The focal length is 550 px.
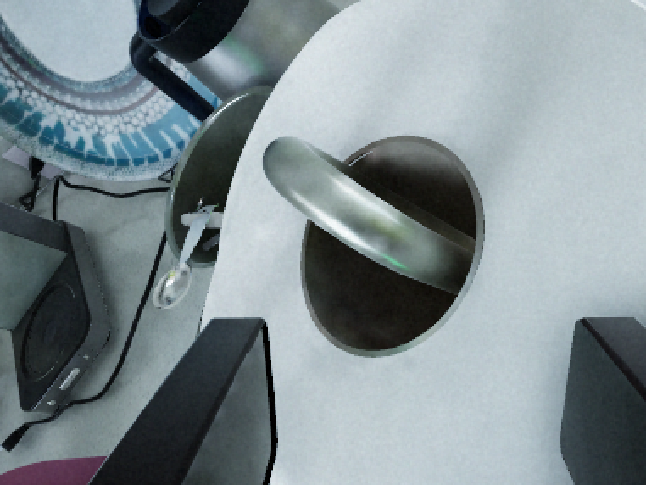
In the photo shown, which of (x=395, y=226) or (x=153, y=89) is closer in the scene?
(x=395, y=226)

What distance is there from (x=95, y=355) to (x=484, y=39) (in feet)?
2.439

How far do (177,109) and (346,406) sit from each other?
2.297 ft

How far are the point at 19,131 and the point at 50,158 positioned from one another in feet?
0.158

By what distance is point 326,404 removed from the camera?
0.349 feet

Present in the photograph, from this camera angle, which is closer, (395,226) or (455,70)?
(395,226)

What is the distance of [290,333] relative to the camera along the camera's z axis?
11.8cm

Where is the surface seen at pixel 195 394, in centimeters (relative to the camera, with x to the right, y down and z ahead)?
(-1.2, 1.5, 5.3)

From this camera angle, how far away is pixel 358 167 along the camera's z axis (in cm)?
12.1

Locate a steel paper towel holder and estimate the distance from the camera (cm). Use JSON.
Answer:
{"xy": [311, 178], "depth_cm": 8.7}

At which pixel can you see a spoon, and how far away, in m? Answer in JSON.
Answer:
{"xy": [178, 280], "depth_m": 0.494}

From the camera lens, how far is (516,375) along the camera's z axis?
8.4 centimetres

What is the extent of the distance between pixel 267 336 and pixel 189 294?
24.48 inches

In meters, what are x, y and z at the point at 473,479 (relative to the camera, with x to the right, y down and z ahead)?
(0.024, 0.038, 0.083)

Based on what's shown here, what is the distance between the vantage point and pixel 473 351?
8.9 cm

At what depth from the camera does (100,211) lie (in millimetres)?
915

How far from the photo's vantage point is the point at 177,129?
0.766 meters

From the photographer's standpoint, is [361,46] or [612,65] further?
[361,46]

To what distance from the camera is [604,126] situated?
0.279 feet
